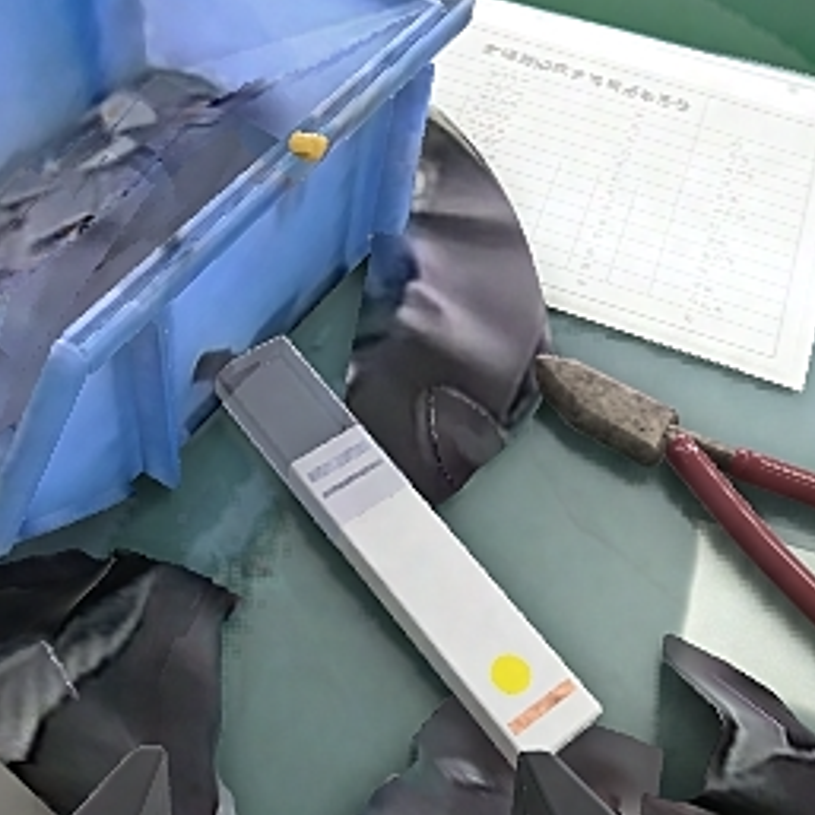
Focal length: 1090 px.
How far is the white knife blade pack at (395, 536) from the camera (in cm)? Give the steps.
Real size ~ 12.3 cm
Edge pixels: (246, 352), (564, 745)
Apparent size = sqrt((564 - 246)**2 + (745 - 352)**2) = 506 px
Depth = focal length * real size / apparent size = 1090 * 12.3 / 506 = 26.5 cm
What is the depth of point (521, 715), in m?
0.237
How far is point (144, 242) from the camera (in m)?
0.303
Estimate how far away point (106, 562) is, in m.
0.227
